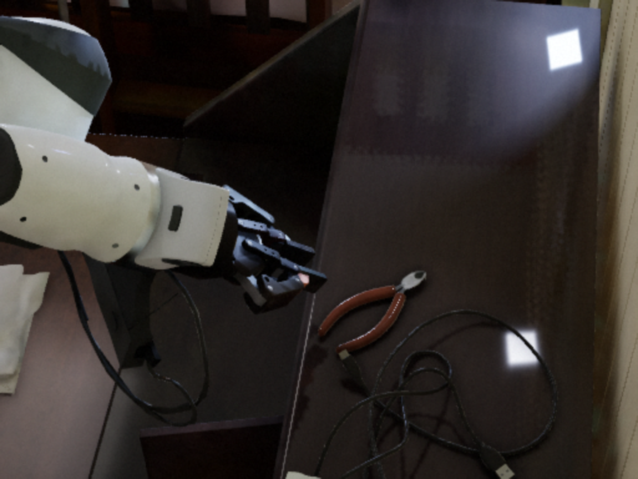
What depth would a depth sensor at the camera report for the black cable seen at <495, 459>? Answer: Estimated at 123 cm.
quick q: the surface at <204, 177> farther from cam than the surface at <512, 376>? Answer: Yes
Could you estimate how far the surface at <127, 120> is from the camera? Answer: Somewhere near 255 cm.
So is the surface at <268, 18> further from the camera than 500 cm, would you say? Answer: No
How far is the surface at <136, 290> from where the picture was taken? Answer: 119 cm.
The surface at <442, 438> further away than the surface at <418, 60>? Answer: No
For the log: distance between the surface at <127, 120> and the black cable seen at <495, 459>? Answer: 146 cm
